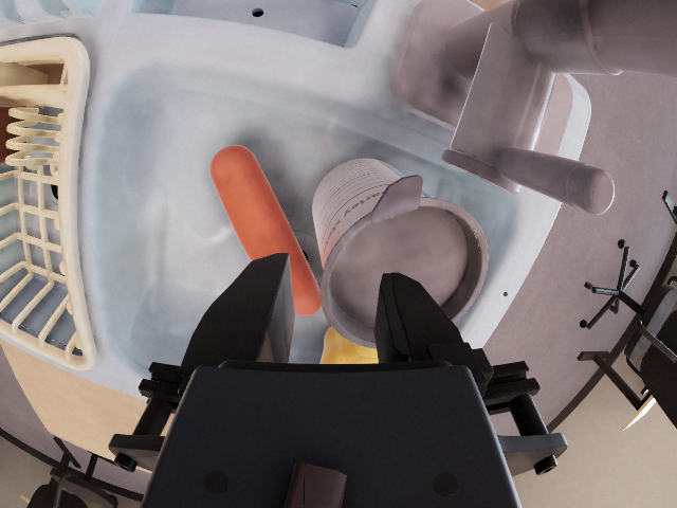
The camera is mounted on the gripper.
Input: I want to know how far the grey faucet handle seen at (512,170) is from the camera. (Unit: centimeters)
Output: About 5.7 cm from the camera.
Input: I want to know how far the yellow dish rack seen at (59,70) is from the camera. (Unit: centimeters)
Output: About 8.9 cm from the camera.
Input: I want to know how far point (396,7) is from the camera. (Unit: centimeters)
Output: About 8.5 cm from the camera.
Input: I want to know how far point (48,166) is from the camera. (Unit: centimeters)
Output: About 12.8 cm from the camera.
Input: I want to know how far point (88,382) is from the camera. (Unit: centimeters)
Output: About 28.7 cm from the camera.
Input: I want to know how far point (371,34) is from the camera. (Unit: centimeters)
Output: About 8.9 cm from the camera.
